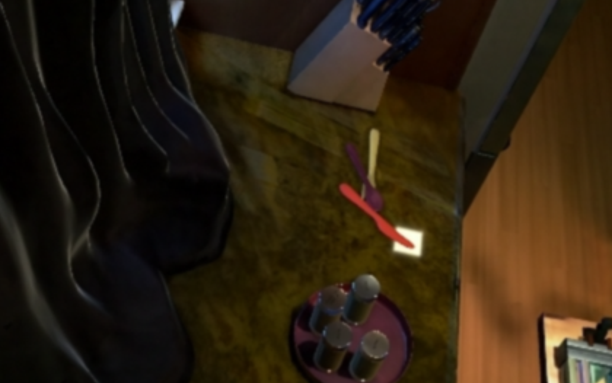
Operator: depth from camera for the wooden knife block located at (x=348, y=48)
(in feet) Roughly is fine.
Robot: 5 ft
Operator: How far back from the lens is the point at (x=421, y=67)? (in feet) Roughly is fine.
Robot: 5 ft
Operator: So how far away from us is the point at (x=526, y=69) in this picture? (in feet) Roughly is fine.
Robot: 5 ft
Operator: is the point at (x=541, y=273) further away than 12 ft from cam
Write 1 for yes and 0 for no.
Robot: 0
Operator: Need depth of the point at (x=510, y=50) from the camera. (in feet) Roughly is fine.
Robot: 5 ft
